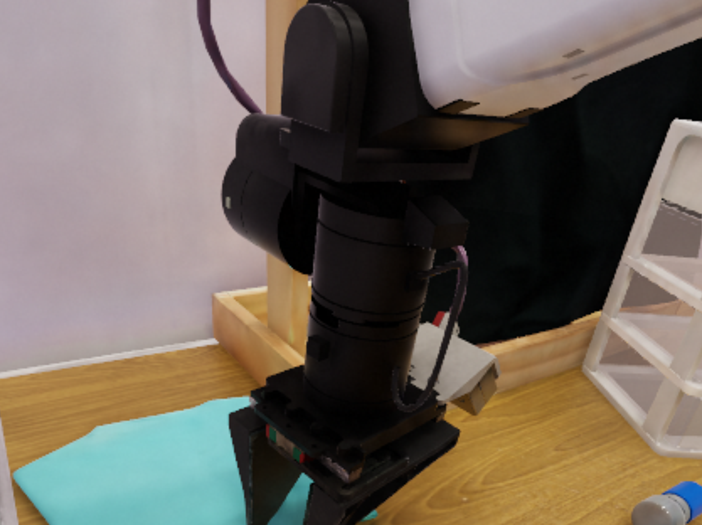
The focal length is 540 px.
If I'm looking through this camera, how far away is the spot at [19, 34]?
Answer: It's about 19.1 in away.
closest to cam between the spot at [140, 315] and the spot at [292, 387]?
Answer: Pretty sure it's the spot at [292, 387].
Which of these is closer to the viewer: the spot at [669, 290] or the spot at [475, 485]?
Answer: Pretty sure it's the spot at [475, 485].
So which is further, the spot at [216, 352] or the spot at [135, 497]?
Answer: The spot at [216, 352] sits farther back.
